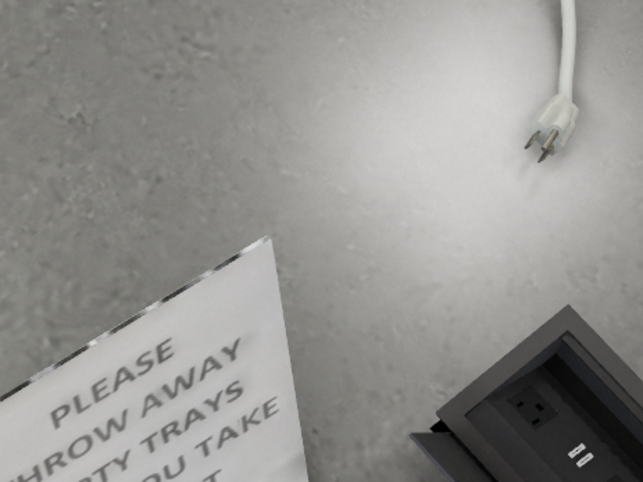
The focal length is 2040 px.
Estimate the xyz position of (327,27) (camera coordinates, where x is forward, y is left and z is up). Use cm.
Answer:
(137.8, -0.4, 14.5)

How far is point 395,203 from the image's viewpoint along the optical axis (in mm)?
1328

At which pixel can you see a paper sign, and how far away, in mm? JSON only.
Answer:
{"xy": [165, 479], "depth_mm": 1127}

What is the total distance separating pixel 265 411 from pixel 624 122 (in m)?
0.367

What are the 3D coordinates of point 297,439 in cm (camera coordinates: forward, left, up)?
(118.7, 1.4, -11.6)

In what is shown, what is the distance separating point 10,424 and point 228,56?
42.8 centimetres

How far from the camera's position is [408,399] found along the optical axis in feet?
4.176

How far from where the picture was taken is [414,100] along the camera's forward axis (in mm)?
1361

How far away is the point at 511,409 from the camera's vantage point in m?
1.286

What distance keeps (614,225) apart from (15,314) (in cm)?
39.2

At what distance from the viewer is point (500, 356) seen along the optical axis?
1.290 m

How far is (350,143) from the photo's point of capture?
1.343 meters

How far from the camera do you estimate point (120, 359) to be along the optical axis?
1024mm

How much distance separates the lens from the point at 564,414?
1309mm

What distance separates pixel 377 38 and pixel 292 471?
32.7 centimetres
